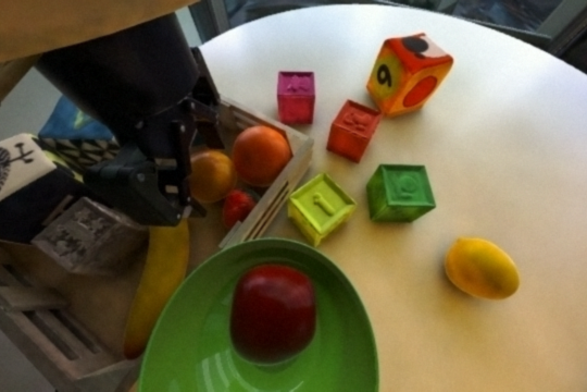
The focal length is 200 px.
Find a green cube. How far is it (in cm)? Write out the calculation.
Location: (403, 199)
Opposite edges: (366, 192), (432, 194)
Size in pixels = √((432 − 366)² + (194 − 192)²) = 66 px
Physical size ≈ 7.7 cm
Distance = focal length × physical size / size in pixels = 200 × 7.7 / 66 = 23.3 cm
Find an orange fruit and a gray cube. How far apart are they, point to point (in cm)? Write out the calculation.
Orange fruit: at (249, 157), depth ≈ 22.3 cm
Gray cube: at (103, 232), depth ≈ 19.3 cm
Offset in the image plane ≈ 15.2 cm
Depth offset = 22.3 − 19.3 = 3.0 cm
Straight-line distance = √(offset in the image plane² + depth offset²) = √(15.2² + 3.0²) = 15.5 cm
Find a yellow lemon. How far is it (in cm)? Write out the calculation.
Location: (470, 262)
Opposite edges: (470, 294), (495, 245)
Size in pixels = √((495 − 470)² + (294 − 245)²) = 55 px
Physical size ≈ 5.6 cm
Distance = focal length × physical size / size in pixels = 200 × 5.6 / 55 = 20.4 cm
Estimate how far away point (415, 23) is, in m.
0.482
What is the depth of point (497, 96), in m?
0.377
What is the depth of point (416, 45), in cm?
29.4
